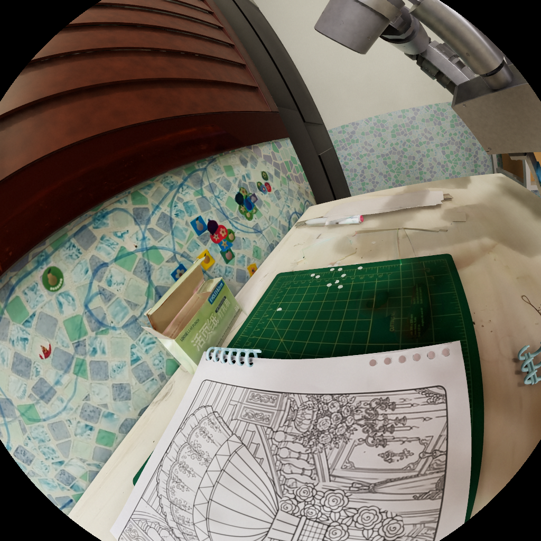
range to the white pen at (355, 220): 13 in.
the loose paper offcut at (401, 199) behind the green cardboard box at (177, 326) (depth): 5 in.
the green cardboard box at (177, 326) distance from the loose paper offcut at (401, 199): 16 in.
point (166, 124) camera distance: 9 in.
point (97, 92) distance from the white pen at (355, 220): 16 in.
